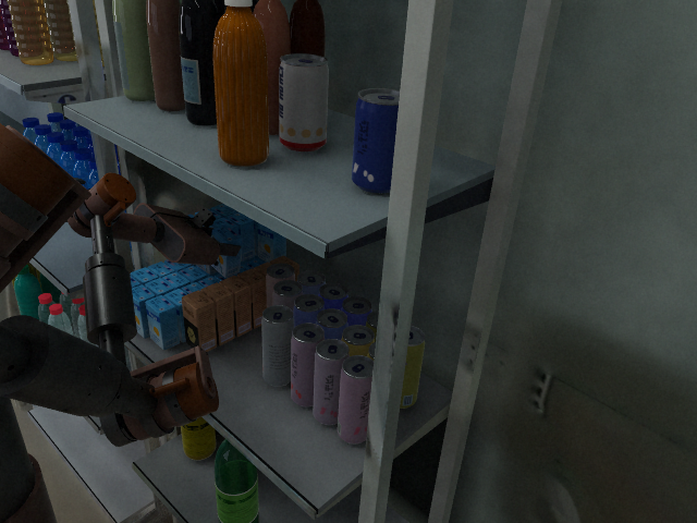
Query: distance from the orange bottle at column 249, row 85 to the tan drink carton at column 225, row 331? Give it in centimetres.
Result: Around 54.4 cm.
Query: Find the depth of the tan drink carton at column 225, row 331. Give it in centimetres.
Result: Around 113.0 cm.
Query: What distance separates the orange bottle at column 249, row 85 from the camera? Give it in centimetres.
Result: Around 72.7 cm.
